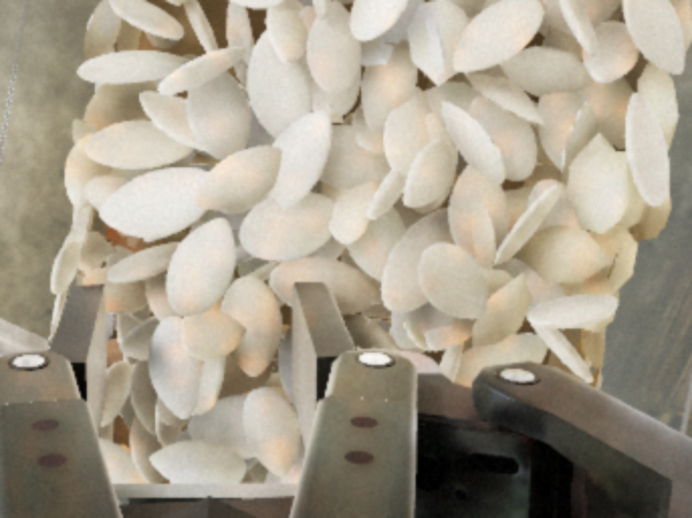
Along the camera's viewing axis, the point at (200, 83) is 20.1 cm out.
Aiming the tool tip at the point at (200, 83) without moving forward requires 0.0 cm to the left and 4.6 cm up.
